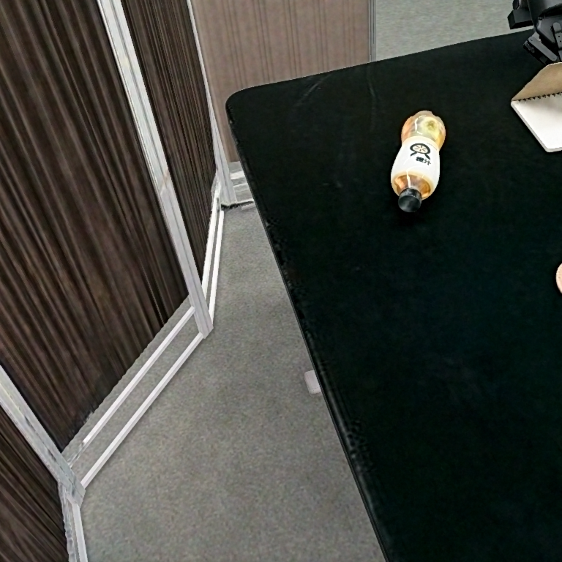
Comparing the orange drink bottle at x=414, y=165 and the spot at pixel x=359, y=71, the more distant object is the spot at pixel x=359, y=71.
From the viewpoint of this photo, the spot at pixel x=105, y=251 is 129 centimetres away.
By my estimate, the spot at pixel x=372, y=456 is 62 centimetres from the camera.
Comparing the spot at pixel x=399, y=263 and the spot at pixel x=439, y=92, the smaller distance from the camera belongs to the spot at pixel x=399, y=263.
The spot at pixel x=25, y=529 lies at roughly 102 centimetres from the camera.
The real-world distance between the spot at pixel x=399, y=263 and the orange drink bottle at x=414, y=165 is approximately 15 centimetres.
The spot at pixel x=1, y=176 appears at a camera distance of 102 centimetres.
The 3D distance between the spot at pixel x=372, y=456 and the spot at pixel x=25, y=529 comes to 69 centimetres.
